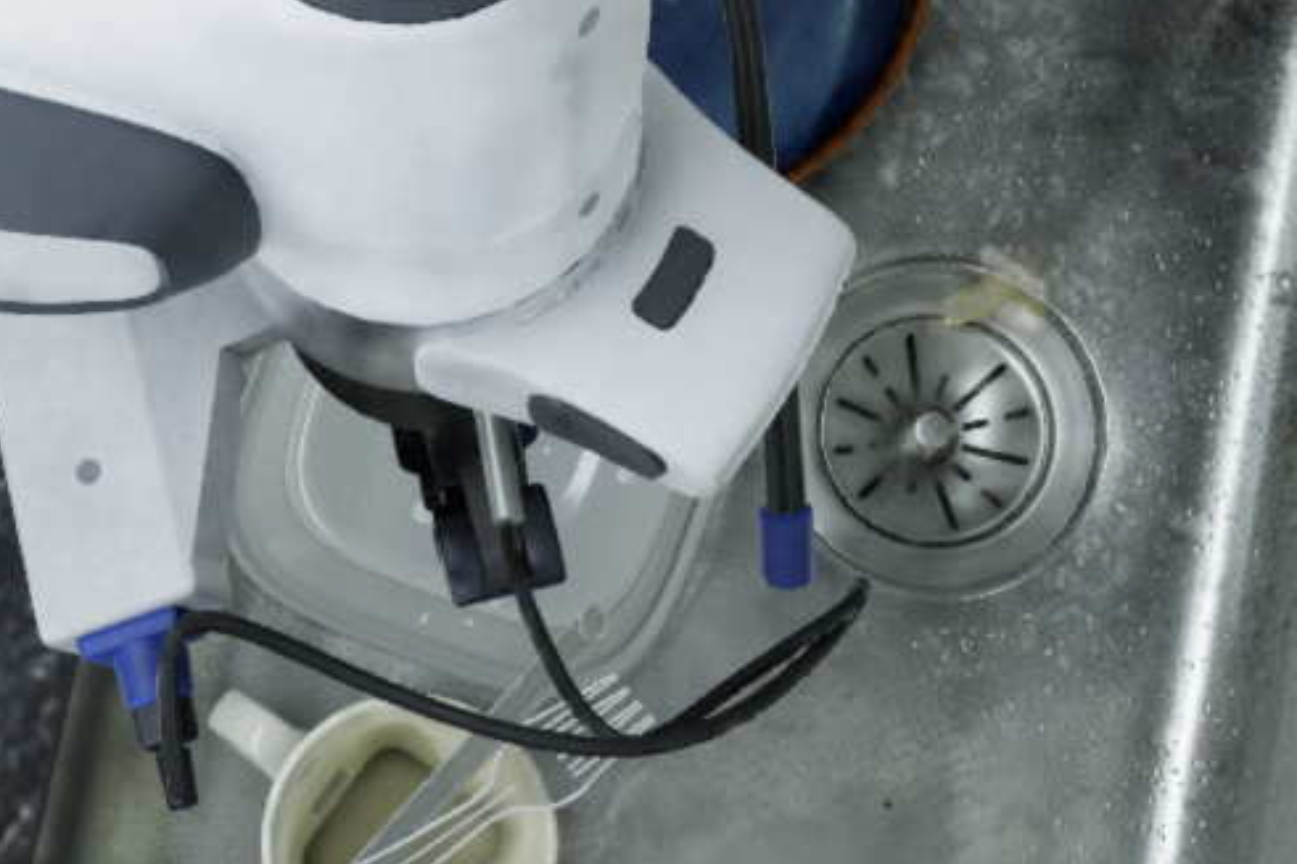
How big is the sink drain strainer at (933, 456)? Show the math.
Real span ~ 8.1 cm
Endpoints: (933, 320), (933, 543)
Span in the image = 543 - 320 = 223 px
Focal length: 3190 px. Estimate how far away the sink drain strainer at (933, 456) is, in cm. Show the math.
Distance = focal length * real span / span in the image = 3190 * 8.1 / 223 = 115.9 cm
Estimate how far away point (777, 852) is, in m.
1.106
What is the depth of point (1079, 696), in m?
1.117
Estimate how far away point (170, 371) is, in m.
0.666
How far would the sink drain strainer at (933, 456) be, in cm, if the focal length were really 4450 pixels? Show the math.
Distance = focal length * real span / span in the image = 4450 * 8.1 / 223 = 161.6 cm
